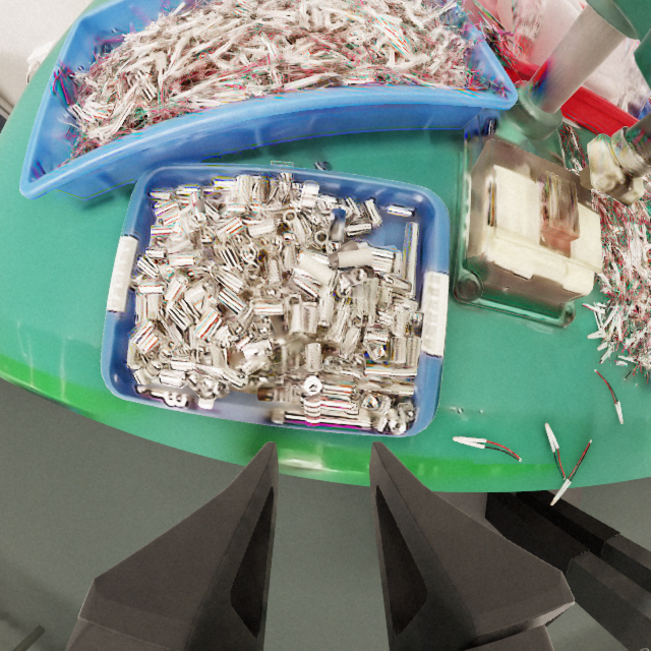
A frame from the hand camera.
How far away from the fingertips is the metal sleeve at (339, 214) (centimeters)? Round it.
14 centimeters
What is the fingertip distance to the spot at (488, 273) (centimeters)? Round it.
16 centimeters
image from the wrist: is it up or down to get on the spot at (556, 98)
up
